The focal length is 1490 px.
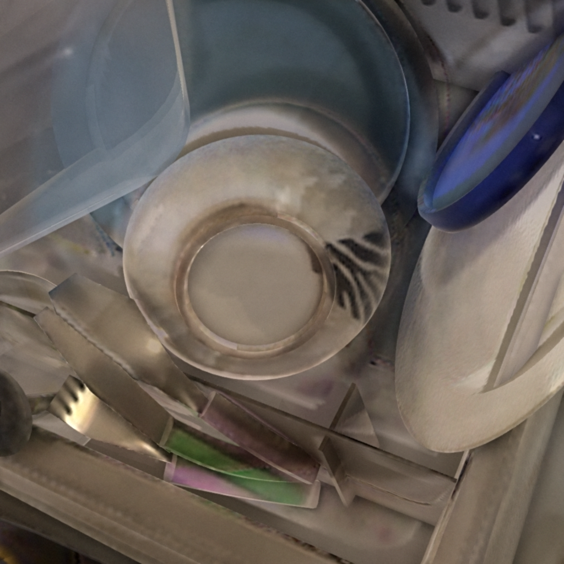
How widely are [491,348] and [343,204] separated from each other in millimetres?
94

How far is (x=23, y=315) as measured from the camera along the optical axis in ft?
2.371

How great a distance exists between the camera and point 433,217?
0.712 metres

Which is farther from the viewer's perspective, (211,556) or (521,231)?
(521,231)

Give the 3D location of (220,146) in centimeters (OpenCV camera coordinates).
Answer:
(-2.9, -6.3, 69.5)

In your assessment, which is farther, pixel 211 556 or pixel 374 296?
pixel 374 296

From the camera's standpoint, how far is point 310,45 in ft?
2.469

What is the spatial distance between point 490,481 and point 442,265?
14.8 centimetres

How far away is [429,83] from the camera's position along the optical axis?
0.779 metres

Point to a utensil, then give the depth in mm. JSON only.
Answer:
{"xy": [126, 322], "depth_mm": 683}

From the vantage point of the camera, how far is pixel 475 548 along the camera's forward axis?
61.3 centimetres

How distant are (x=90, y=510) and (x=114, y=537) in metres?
0.041

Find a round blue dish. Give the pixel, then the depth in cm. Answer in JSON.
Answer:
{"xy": [505, 153], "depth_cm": 69.3}

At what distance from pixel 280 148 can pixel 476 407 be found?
152 millimetres

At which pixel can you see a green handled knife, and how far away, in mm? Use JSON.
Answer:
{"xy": [97, 372], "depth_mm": 672}

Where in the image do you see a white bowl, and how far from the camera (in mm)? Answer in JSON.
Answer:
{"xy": [224, 282], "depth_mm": 674}

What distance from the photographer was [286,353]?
0.685 metres

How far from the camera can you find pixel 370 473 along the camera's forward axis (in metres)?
0.685

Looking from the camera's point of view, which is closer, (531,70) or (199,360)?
(199,360)

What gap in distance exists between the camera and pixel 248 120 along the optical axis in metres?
0.743

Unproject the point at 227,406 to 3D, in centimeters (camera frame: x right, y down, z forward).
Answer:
(-2.5, 5.7, 67.7)
